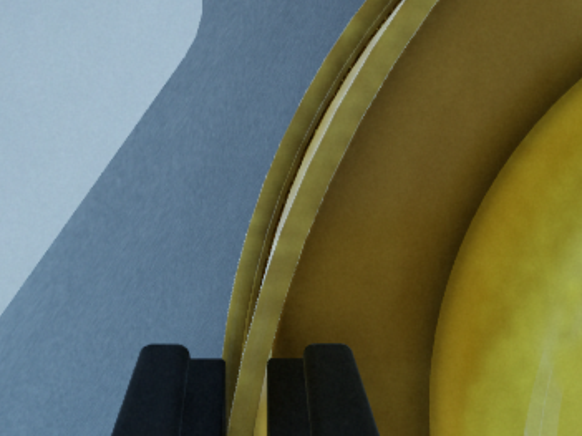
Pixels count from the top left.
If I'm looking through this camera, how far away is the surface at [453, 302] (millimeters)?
101 millimeters

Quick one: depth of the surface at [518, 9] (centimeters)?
9.9 centimeters

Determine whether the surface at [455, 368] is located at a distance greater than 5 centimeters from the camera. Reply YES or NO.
YES

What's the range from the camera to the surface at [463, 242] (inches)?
4.1 inches

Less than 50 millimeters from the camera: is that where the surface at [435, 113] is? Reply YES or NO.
NO

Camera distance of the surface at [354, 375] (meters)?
0.072 meters

